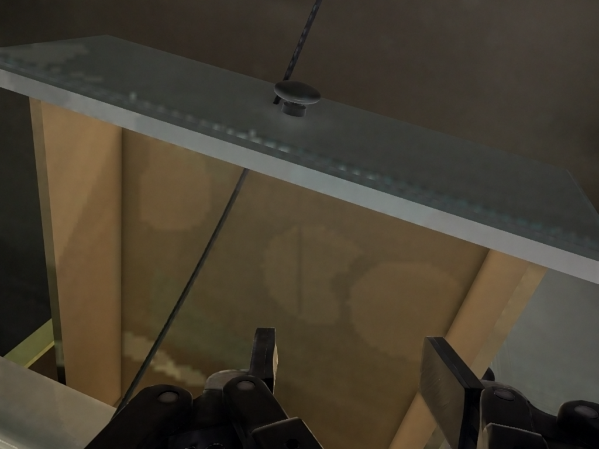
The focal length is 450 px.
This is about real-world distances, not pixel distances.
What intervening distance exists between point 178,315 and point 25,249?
4.944 feet

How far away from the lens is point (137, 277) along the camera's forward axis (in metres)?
0.498

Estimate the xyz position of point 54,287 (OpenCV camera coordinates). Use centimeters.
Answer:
(-22.1, 5.7, 40.6)

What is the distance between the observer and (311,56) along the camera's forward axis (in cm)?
107.8

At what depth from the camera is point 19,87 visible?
0.942 feet

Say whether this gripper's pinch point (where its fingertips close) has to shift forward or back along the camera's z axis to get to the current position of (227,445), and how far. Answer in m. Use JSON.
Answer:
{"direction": "back", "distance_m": 0.057}

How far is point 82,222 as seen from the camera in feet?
1.336

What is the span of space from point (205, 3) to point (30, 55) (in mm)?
904

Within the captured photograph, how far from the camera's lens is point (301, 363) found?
480 millimetres

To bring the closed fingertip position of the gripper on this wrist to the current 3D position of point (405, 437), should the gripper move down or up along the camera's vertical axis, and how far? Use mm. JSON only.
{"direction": "down", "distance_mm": 156}

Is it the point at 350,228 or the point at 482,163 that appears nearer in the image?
the point at 482,163

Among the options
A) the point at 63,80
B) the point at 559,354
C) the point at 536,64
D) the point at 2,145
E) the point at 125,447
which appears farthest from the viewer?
the point at 2,145

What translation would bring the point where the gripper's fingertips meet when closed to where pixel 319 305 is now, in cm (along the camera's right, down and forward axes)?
(0.1, 3.1, 27.2)

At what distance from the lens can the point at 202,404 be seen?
0.378ft

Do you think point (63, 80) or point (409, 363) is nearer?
point (63, 80)

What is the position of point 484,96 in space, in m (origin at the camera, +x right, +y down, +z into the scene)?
(0.411, -0.286, 1.003)

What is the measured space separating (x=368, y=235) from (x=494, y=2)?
2.568ft

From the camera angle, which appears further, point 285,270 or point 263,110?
point 285,270

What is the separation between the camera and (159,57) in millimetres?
365

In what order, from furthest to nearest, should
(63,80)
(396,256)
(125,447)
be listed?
(396,256), (63,80), (125,447)

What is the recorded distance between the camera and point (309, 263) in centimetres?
42.0

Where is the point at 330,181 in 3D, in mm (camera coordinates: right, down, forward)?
(17, -24, 251)

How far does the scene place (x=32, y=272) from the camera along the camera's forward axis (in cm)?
175.9

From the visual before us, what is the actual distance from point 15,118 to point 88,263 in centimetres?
128.1

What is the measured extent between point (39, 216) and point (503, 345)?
1575 millimetres

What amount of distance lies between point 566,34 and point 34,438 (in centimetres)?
108.1

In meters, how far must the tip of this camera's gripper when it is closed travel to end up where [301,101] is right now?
0.181
